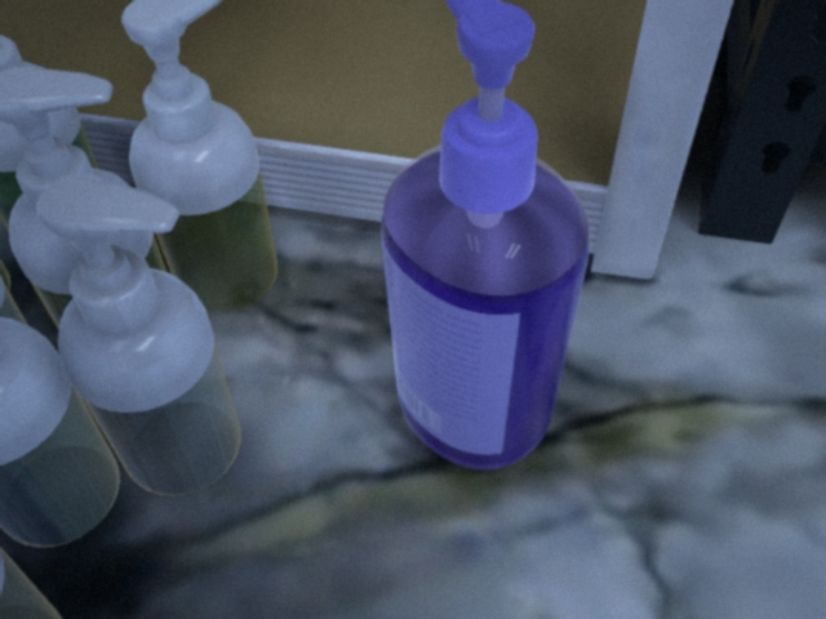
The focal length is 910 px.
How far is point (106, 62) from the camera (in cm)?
48.4
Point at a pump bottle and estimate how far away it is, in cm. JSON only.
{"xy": [174, 365], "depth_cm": 32.0}
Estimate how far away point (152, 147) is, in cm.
37.4
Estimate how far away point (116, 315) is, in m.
0.30
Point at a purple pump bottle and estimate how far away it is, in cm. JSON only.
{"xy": [451, 283], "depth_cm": 29.1}
